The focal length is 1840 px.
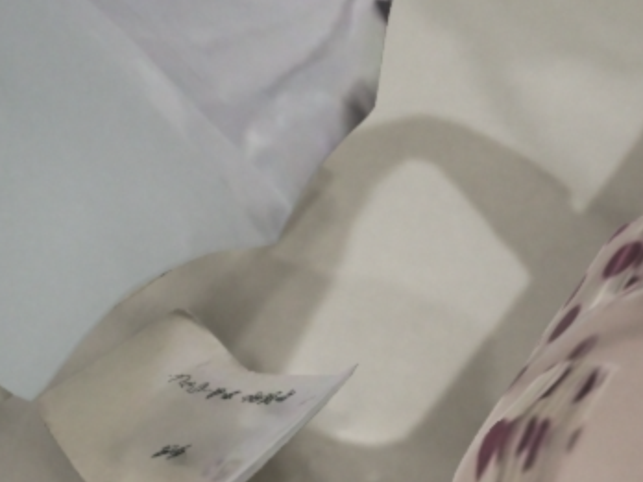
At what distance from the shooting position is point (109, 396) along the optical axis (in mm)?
393

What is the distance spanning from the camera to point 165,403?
38.4cm

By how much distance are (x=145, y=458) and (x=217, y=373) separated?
2.6 centimetres

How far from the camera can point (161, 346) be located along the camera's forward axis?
402 millimetres

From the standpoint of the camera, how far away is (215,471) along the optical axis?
0.346 m

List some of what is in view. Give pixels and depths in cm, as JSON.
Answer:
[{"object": "white paper label", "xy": [180, 394], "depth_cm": 38.4}]

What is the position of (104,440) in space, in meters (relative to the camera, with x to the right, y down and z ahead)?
(-0.045, 0.042, 0.383)

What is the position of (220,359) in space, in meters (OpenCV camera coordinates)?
(-0.021, 0.025, 0.388)

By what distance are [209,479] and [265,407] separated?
0.067 feet

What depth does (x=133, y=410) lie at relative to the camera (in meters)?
0.386

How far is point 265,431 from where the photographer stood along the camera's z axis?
0.347 metres

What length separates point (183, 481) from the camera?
351mm

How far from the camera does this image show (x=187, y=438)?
1.206ft
